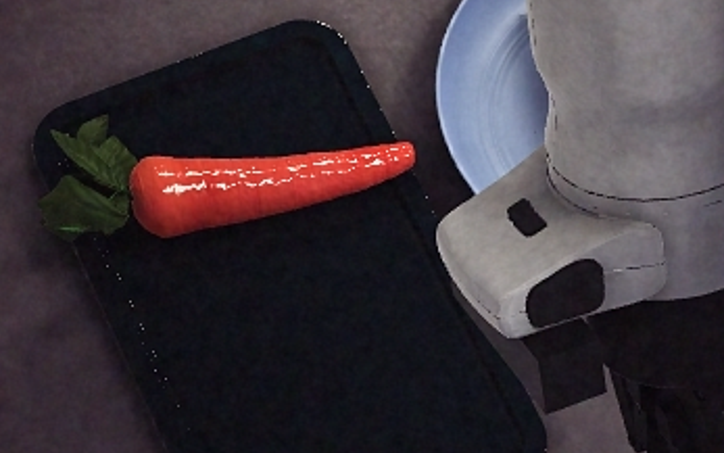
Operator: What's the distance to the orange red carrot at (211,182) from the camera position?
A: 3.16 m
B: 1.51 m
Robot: B
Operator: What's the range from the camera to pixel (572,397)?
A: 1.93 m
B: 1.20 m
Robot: B
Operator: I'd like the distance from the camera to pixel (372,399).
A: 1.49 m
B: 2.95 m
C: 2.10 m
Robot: A
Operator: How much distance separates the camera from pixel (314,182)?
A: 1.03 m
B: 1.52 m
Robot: B
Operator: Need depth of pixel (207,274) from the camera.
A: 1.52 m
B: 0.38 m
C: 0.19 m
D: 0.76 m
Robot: A
